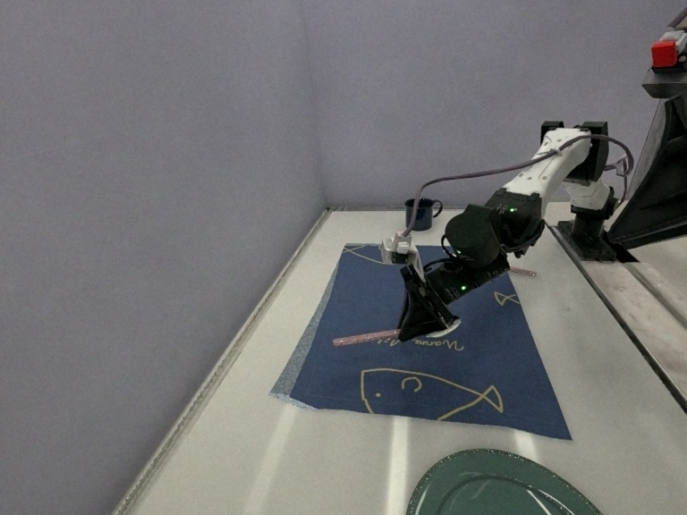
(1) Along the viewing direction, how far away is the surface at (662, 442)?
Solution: about 42.0 cm
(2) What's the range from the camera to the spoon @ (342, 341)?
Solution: about 54.2 cm
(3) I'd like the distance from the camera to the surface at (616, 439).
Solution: about 42.8 cm
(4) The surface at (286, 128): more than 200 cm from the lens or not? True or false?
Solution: false
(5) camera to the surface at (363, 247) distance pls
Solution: about 96.0 cm
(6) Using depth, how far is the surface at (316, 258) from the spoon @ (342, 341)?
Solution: about 41.8 cm
